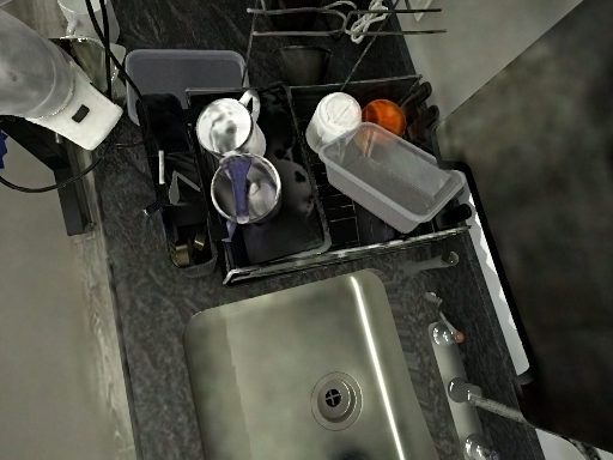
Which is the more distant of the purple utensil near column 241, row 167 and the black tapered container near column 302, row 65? The black tapered container
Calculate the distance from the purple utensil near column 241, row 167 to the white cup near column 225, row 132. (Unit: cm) ~11.8 cm
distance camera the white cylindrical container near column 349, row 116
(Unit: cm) ~55.9 cm
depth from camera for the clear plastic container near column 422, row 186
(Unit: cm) ~55.7 cm
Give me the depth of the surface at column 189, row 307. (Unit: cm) ~58.6 cm
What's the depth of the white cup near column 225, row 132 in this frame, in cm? ~54.7 cm
